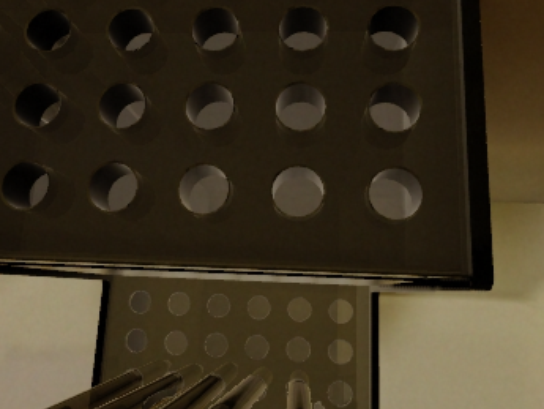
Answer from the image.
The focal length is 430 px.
Q: Would you say the surface at (388, 92) is behind the transparent slender cylinder seen at (186, 405), depth-wise, from the camera's view?
A: No.
Q: Depth estimate for the surface at (379, 10), please. Reply in plain English.
A: It's roughly 0.100 m from the lens.
Q: Of the two, the surface at (470, 281) and the surface at (46, 98), which one is farther back? Reply in plain English.
A: The surface at (46, 98) is more distant.
Q: What's the camera depth reading for the surface at (35, 29)? Reply in plain English.
A: 0.108 m from the camera.
Q: What is the true 3D distance from the surface at (464, 78) to the transparent slender cylinder seen at (186, 405)? Reply in plain English.
A: About 0.144 m apart.
Q: I'm wondering how far the surface at (379, 10) is from the surface at (46, 98). Reply in plain English.
A: Best guess: 0.084 m.
Q: What distance separates the surface at (197, 106) from the camera? Reply in plain English.
A: Maybe 0.106 m.
Q: From this vantage point, how far off is the surface at (464, 78)? Reply in plain English.
A: Looks like 0.092 m.
